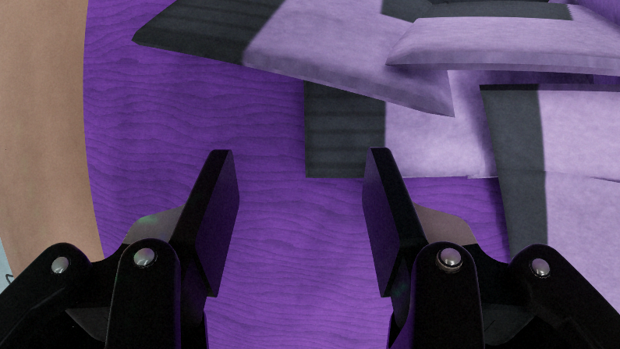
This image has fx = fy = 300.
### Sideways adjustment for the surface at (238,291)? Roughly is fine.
Left 0.03 metres.

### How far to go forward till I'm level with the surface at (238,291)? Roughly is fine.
~0.01 metres.

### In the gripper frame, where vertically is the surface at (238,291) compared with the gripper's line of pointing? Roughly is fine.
Down 0.09 metres.

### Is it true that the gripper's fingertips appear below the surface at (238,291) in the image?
No.

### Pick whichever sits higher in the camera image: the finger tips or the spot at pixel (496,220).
The finger tips.

